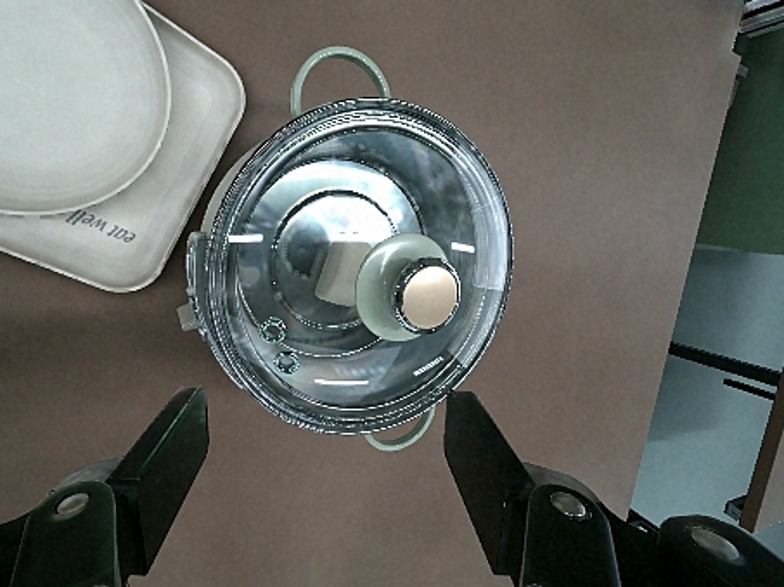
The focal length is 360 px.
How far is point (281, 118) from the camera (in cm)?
34.6
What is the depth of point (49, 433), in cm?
31.8
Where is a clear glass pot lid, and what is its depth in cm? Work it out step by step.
Location: (407, 246)
Opposite edges: (313, 420), (414, 117)
Size in the image = √((414 - 313)² + (420 - 117)²) = 319 px
Physical size ≈ 21.2 cm
Distance from the camera = focal length × physical size / size in the image = 360 × 21.2 / 319 = 23.9 cm
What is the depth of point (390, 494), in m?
0.474
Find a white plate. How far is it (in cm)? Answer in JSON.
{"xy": [71, 87], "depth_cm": 27.7}
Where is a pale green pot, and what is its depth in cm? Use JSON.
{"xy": [201, 265], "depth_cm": 23.2}
